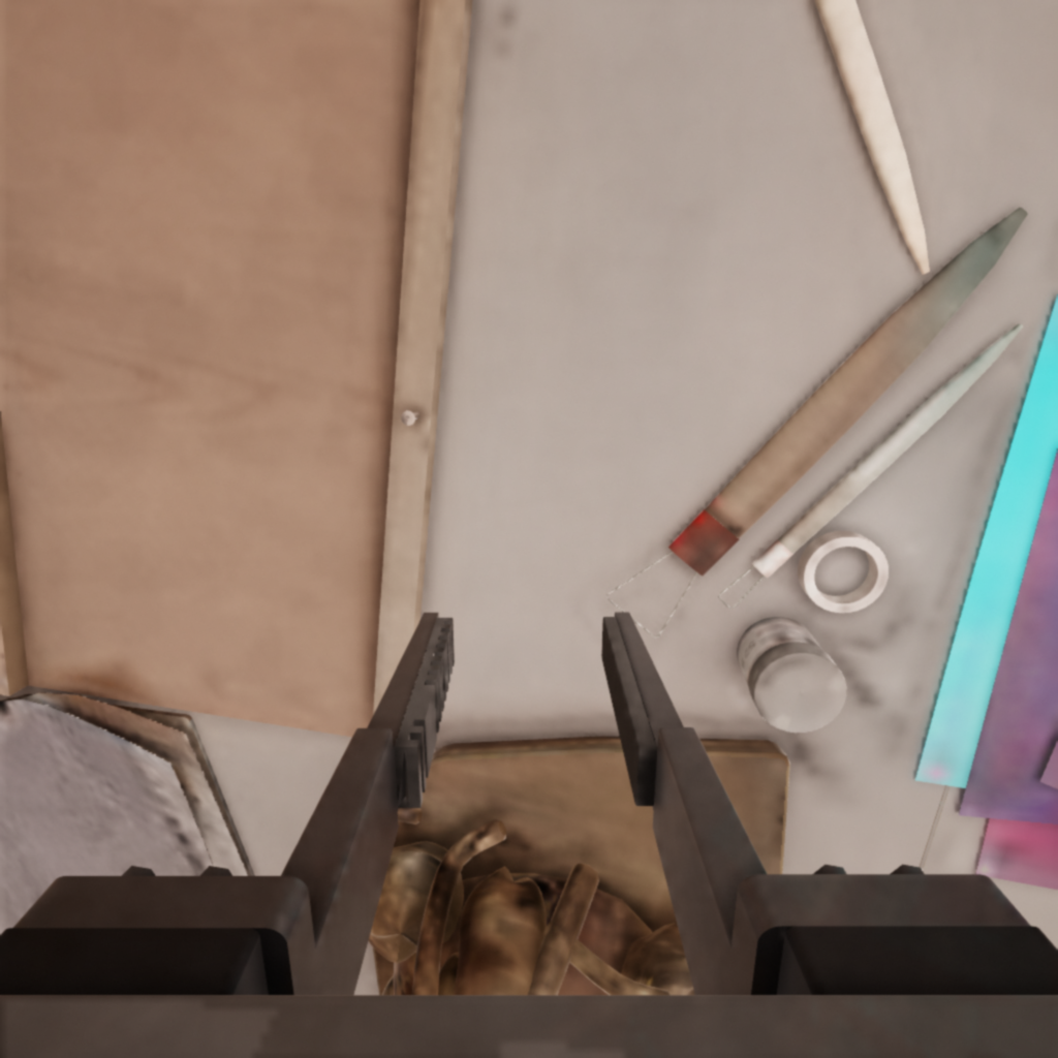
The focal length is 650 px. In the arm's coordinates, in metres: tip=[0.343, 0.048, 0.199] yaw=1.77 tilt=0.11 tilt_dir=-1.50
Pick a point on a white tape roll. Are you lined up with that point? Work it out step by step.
White tape roll: pixel (838, 538)
Where the gripper would land: (569, 470)
Offset right in the picture: about 0.151 m
Offset up in the picture: about -0.032 m
Picture right, in the arm's axes = (cos(yaw), sin(yaw)) = (cos(1.77), sin(1.77)) = (-0.198, 0.980)
Picture up, in the arm's axes = (-sin(yaw), cos(yaw)) = (-0.980, -0.198)
Move = offset right * picture right + offset up * picture up = 0.151 * (-0.198, 0.980) + (-0.032) * (-0.980, -0.198) = (0.001, 0.154) m
Target = tip + move = (0.343, 0.048) + (0.001, 0.154) = (0.344, 0.202) m
Length of the move = sqrt(0.001^2 + 0.154^2) = 0.154 m
Lined up (within 0.02 m)? 0.154 >= 0.02, so no
